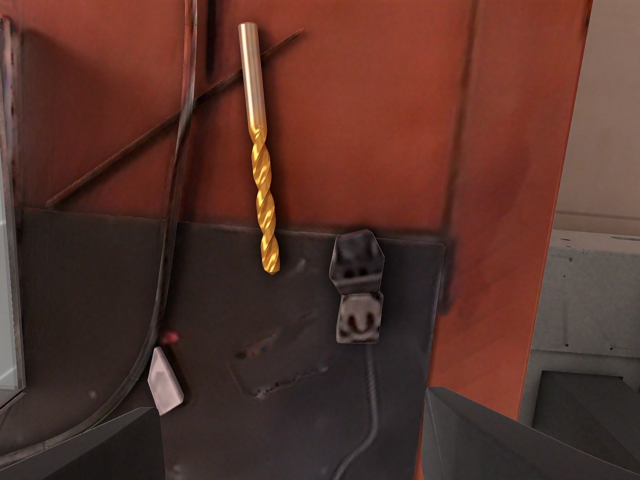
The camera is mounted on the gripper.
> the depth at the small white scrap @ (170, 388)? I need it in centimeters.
20.1 cm
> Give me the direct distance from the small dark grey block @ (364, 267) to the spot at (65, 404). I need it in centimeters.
14.4 cm
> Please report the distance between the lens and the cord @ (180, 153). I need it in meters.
0.182 m
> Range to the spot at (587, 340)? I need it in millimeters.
707 mm
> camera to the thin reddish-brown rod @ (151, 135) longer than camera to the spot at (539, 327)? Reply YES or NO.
NO
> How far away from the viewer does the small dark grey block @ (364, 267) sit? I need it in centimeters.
18.3 cm
